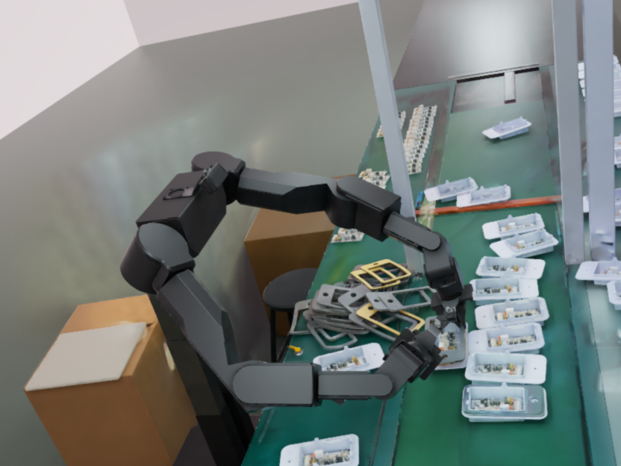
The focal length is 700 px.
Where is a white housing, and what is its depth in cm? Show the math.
Pixel: (514, 340)
Edges: (468, 338), (543, 338)
Size in the image = 543 - 468 = 75 px
Real size ≈ 17.9 cm
Distance from the camera = focal length × real size / size in the image = 700 × 17.9 / 75 = 167.1 cm
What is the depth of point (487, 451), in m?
1.465
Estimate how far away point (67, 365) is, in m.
2.527
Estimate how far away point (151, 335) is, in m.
2.602
